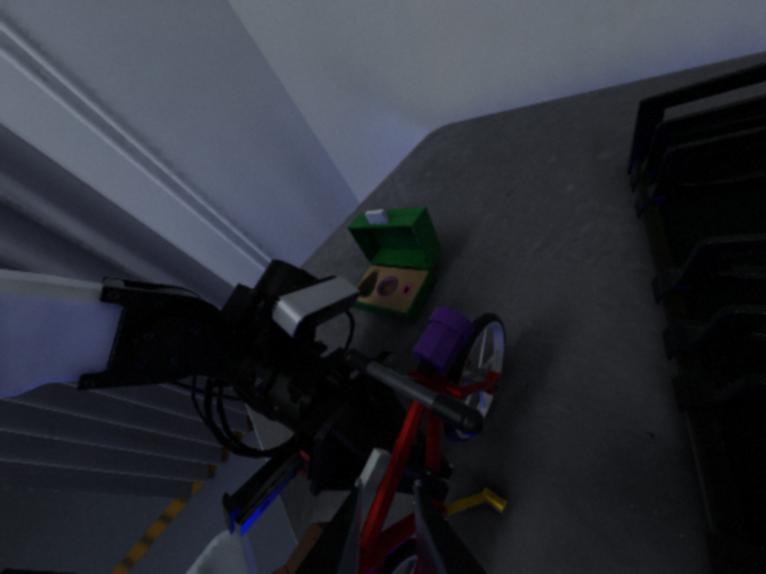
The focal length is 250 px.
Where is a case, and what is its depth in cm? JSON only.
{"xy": [391, 238], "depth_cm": 38.5}
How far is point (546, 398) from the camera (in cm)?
21.0
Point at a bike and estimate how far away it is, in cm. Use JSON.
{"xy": [385, 467], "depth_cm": 11.6}
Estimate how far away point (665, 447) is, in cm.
16.4
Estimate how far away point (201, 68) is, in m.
0.856
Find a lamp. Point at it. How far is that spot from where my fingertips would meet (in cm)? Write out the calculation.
Where the fingertips would meet: pixel (387, 498), depth ≈ 9.3 cm
Lamp: pixel (445, 352), depth ≈ 12.9 cm
Ahead = object depth - fingertip depth = 12.9 - 9.3 = 3.6 cm
Right of the fingertips ≈ 3.0 cm
Down from the fingertips ≈ -4.5 cm
Total distance = √(ahead² + right² + down²) = √(3.6² + 3.0² + (-4.5)²) = 6.5 cm
